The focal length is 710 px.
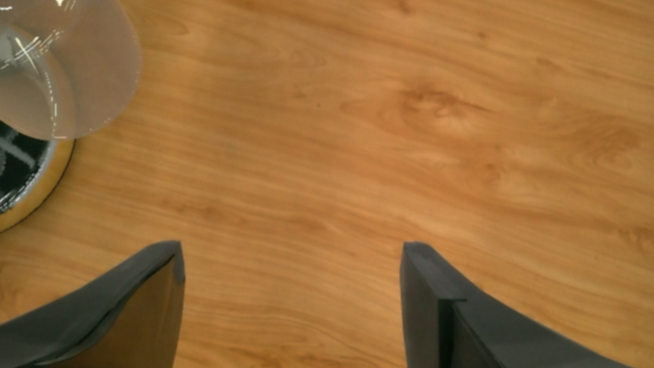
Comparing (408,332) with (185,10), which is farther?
(185,10)

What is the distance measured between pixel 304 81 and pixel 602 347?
0.822 ft

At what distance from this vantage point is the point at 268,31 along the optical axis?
47.1 cm

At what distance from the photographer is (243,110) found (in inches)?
18.11

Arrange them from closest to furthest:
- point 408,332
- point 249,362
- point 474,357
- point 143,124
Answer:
point 474,357
point 408,332
point 249,362
point 143,124

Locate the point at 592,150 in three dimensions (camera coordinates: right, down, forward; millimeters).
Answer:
(172, -21, 458)

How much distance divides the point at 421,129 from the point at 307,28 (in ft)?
0.34

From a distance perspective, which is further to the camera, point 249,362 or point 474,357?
point 249,362

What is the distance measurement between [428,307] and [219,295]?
0.34m

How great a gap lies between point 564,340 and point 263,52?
0.40m

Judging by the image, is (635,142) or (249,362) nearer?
(249,362)

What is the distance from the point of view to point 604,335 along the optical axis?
435 millimetres

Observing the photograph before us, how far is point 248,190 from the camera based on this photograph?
450 millimetres

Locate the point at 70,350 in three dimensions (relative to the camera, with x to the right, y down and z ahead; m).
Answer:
(-0.032, 0.021, 0.089)

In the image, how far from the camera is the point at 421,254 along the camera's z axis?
0.435ft

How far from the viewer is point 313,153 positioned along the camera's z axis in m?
0.46

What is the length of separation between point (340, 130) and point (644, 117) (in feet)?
0.66

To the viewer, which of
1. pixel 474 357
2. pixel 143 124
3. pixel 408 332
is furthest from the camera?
pixel 143 124

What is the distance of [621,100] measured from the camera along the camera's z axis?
465 mm

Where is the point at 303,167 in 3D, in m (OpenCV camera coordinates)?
(-0.015, -0.011, 0.453)

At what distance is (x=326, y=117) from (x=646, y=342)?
9.57 inches

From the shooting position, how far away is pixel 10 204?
0.42 m

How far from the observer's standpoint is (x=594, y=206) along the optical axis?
0.45 meters
